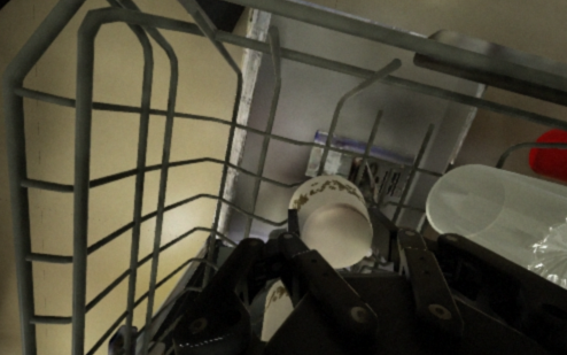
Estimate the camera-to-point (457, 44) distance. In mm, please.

Approximately 83 mm

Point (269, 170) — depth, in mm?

Approximately 531 mm

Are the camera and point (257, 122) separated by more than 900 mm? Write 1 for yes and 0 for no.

0

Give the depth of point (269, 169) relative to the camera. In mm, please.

Approximately 530 mm

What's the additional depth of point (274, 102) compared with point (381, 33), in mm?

Approximately 84 mm

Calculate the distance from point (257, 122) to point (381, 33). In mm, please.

Approximately 431 mm

